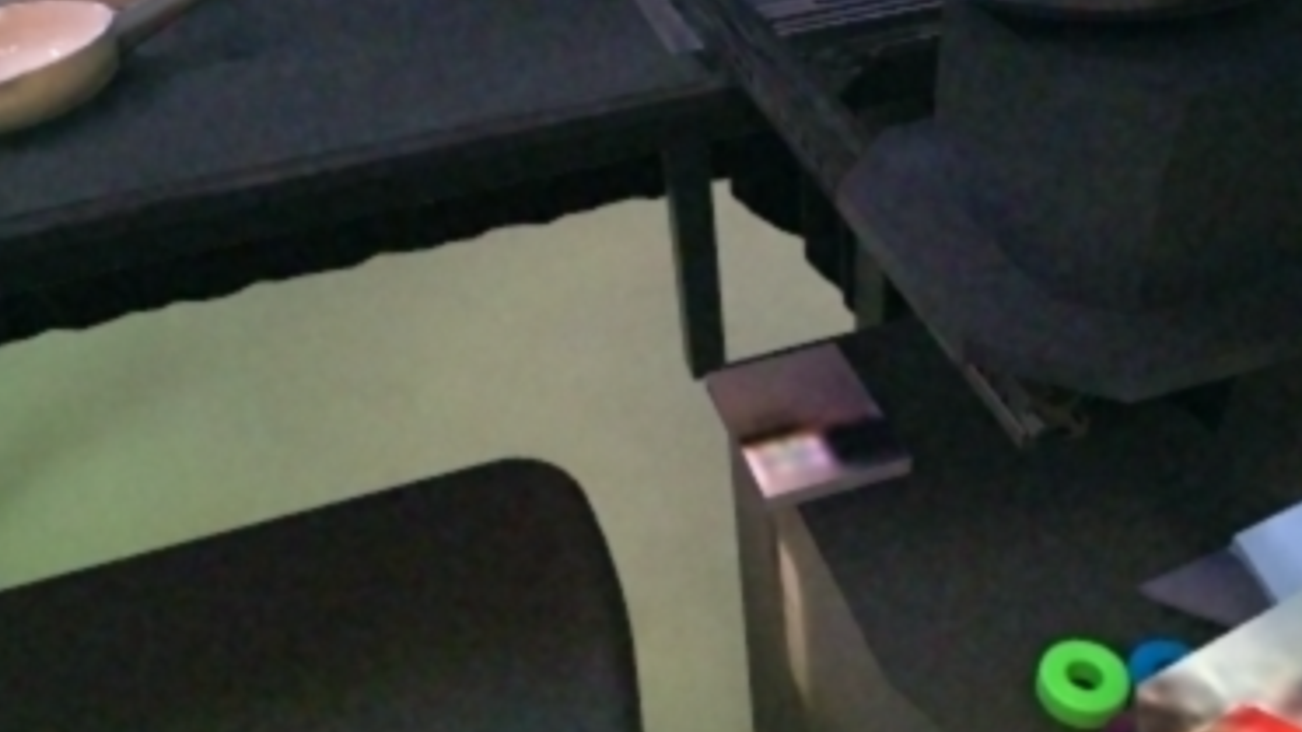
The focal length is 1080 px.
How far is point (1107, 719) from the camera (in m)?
0.466
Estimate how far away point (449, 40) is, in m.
0.566
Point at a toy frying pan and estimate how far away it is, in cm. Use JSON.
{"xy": [61, 71], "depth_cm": 51.8}
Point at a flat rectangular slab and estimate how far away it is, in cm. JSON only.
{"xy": [778, 439], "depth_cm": 61.3}
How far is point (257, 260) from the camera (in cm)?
133.7
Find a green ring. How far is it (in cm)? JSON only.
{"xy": [1097, 674], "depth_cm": 48.0}
